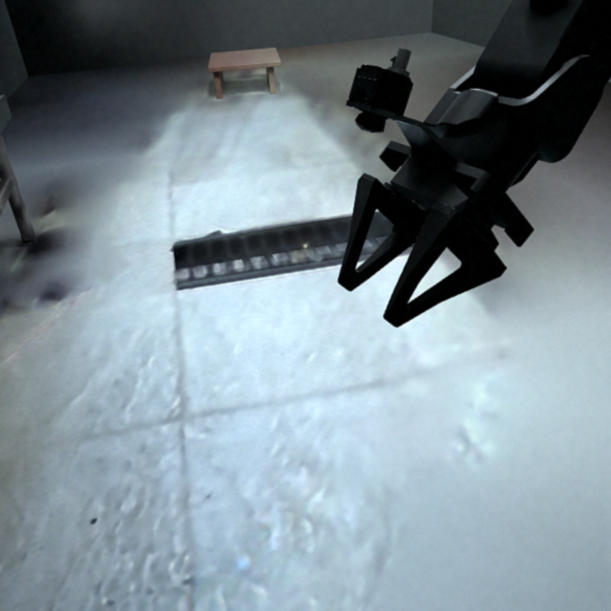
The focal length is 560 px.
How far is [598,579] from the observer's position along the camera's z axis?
0.783 meters

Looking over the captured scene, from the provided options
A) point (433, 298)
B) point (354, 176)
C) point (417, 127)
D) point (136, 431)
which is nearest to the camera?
point (417, 127)

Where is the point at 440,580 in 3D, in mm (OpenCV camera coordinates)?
(192, 392, 796)

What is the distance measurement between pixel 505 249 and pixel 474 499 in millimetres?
894

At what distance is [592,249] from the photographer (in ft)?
5.147

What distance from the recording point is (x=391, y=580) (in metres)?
0.801

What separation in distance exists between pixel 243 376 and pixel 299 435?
0.217 meters

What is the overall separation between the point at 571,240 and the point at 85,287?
1.399m

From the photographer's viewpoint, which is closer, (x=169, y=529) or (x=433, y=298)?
(x=433, y=298)

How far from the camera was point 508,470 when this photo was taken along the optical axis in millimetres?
951

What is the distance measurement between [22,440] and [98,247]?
2.755 ft

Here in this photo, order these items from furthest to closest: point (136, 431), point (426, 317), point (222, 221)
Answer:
point (222, 221), point (426, 317), point (136, 431)

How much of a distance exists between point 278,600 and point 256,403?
41.2 centimetres

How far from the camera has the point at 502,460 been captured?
38.15 inches

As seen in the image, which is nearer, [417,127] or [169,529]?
[417,127]

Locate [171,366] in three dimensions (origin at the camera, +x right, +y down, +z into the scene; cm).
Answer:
(-30.0, 13.6, 125.2)

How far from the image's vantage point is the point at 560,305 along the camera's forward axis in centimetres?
134.9

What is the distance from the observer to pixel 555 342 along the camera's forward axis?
123.4 cm

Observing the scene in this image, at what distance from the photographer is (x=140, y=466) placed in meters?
1.012

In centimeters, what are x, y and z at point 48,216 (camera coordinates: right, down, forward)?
(-93.6, -32.5, 203.6)

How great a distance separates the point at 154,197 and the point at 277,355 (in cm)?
113.5

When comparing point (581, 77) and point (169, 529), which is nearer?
point (581, 77)

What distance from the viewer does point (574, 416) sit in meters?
1.044
